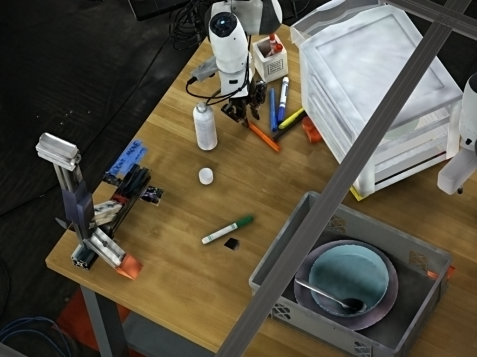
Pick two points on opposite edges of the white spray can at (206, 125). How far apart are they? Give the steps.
Real span ~ 4.9 cm
Edges: (195, 127), (214, 124)
Span in pixels = sqrt((214 - 195)**2 + (127 - 124)**2) = 19 px
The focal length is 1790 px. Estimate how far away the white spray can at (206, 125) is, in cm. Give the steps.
Depth = focal length * real span / span in pixels = 1790 * 4.9 / 19 = 461.6 cm
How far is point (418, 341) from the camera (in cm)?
418.1
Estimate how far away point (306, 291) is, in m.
4.268
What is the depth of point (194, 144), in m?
4.524
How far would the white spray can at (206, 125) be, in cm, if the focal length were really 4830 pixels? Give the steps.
Depth = focal length * real span / span in pixels = 4830 * 4.9 / 19 = 1245.6 cm
